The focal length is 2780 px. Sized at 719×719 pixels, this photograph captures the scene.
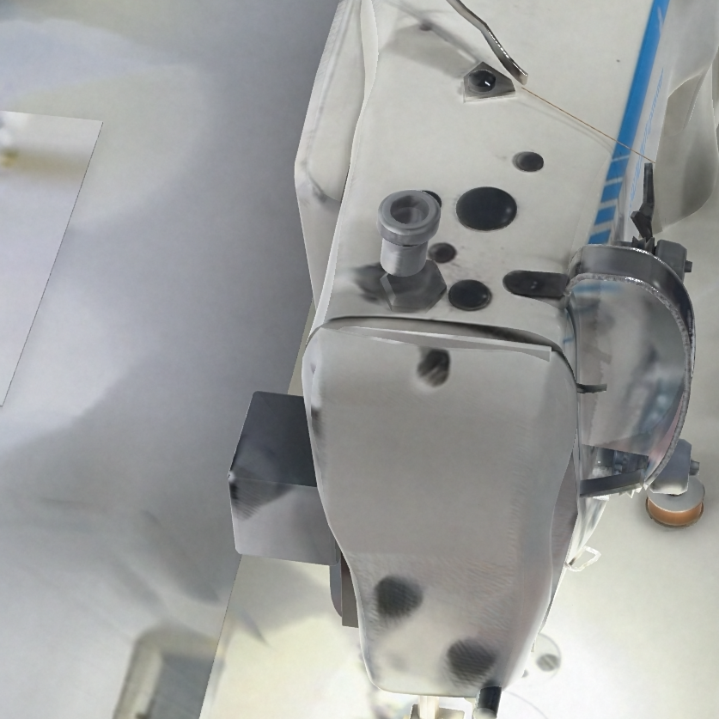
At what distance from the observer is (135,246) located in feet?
3.576

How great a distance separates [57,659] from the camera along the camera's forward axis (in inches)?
37.32

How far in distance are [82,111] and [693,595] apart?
1.141ft

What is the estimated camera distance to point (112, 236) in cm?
109.4

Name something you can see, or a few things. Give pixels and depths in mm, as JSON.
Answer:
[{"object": "grey knob", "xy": [399, 211], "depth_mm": 744}]

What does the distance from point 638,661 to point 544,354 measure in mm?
223

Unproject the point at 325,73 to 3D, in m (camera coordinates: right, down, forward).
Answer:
(-0.011, -0.087, 0.849)

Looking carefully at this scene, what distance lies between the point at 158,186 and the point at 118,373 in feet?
0.341

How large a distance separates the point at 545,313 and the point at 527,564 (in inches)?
3.26

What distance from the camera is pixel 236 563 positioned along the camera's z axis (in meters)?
0.977

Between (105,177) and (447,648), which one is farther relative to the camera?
(105,177)

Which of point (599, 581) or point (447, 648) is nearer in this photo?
point (447, 648)

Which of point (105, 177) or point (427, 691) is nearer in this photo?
point (427, 691)

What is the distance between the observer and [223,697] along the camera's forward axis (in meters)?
0.935

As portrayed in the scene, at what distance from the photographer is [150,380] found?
1039 millimetres

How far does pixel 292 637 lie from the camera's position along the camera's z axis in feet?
3.123

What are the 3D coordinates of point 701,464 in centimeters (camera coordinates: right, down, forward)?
(12.4, 3.8, 100.5)

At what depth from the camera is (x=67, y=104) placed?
45.27 inches
